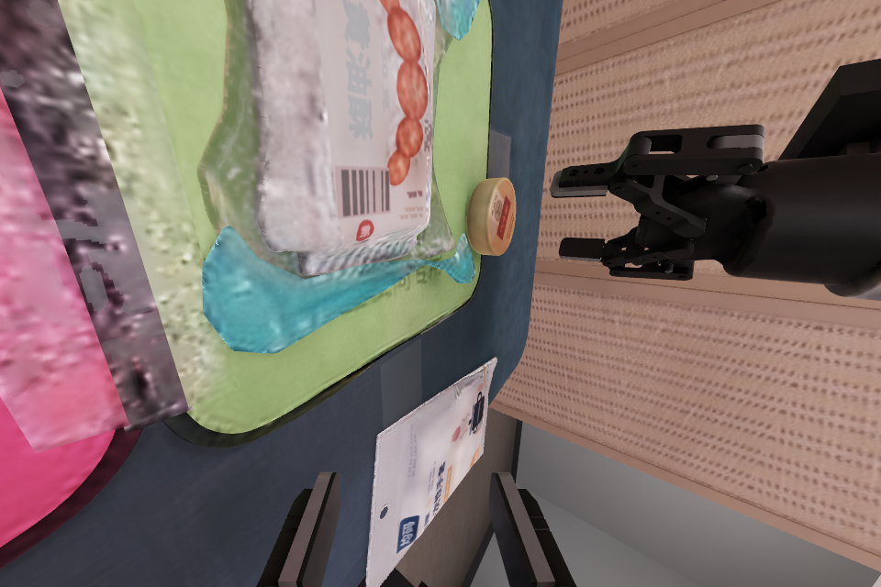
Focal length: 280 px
How distant is the spot at pixel (741,186) from the gripper fingertips? Round it.
Approx. 25 centimeters.

Which side would I find the round tan cylinder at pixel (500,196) on relative to my fingers, left or right?
Right.

Say the move that gets the fingers lined up with the spot at pixel (277,396). Round it.
7 centimeters left, then 2 centimeters up.

Side of the spot at pixel (179,27) with respect to the end effector: left or right?
Left.

Before grasping, in my camera's picture, do I need to go up or down to point straight at the round tan cylinder?
Up.

Which direction, up or down in its own view, must the hand go to point right at the spot at pixel (179,27)?
Up.

